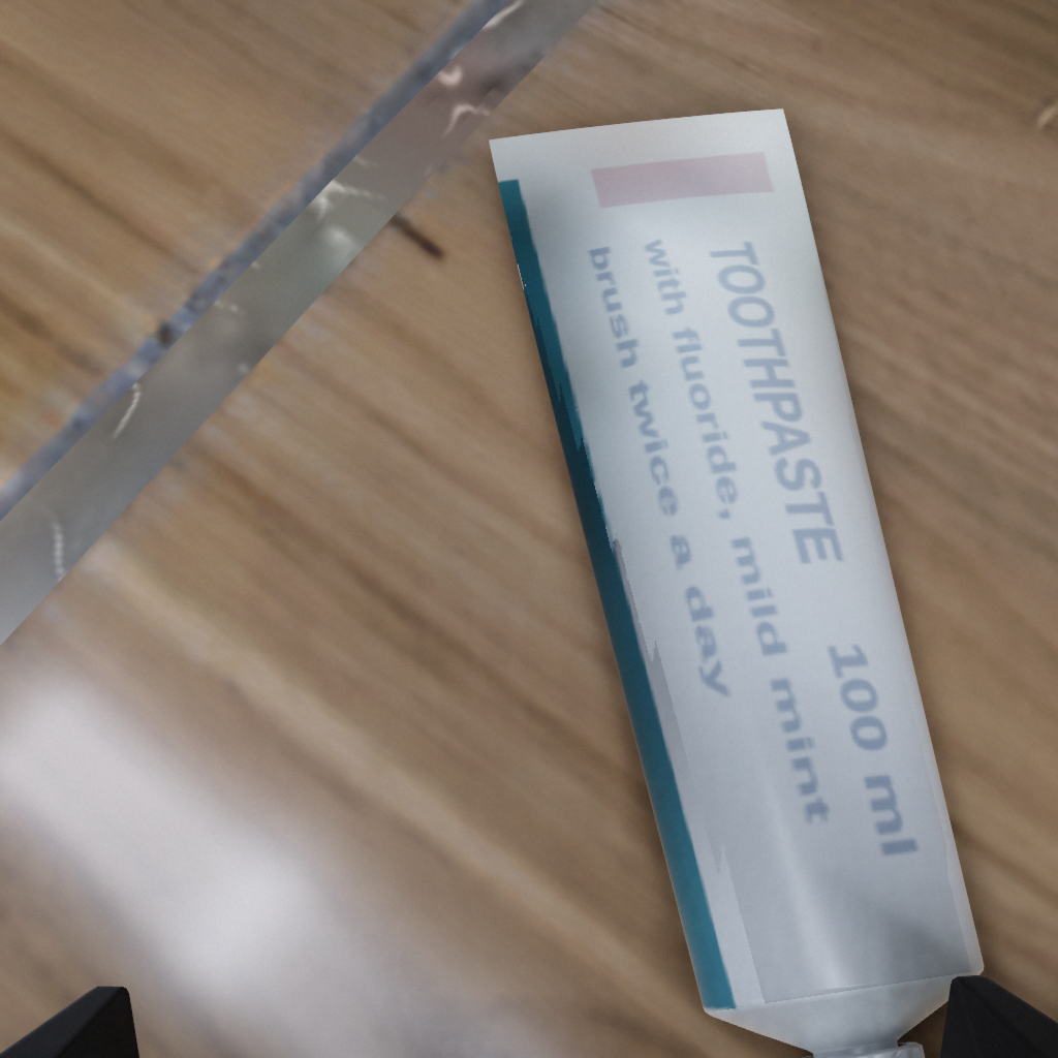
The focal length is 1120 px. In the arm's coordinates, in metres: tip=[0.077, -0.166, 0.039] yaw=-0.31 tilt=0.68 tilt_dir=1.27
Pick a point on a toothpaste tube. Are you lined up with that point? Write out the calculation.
Toothpaste tube: pixel (847, 811)
Going straight down, the gripper lands at: (537, 990)
Gap right in the image ≈ 0.040 m
Gap up in the image ≈ 0.023 m
Image right, in the arm's axes = (cos(yaw), sin(yaw)) = (cos(-0.31), sin(-0.31)) = (0.952, -0.305)
Image up, in the arm's axes = (-sin(yaw), cos(yaw)) = (0.305, 0.952)
Move = gap right × image right + gap up × image up = 0.040 × (0.952, -0.305) + 0.023 × (0.305, 0.952) = (0.045, 0.010) m
Target = tip + move = (0.077, -0.166) + (0.045, 0.010) = (0.122, -0.156) m
Distance to move = √(0.045² + 0.010²) = 0.046 m
Lined up (within 0.02 m)? 0.046 ≥ 0.02, so no
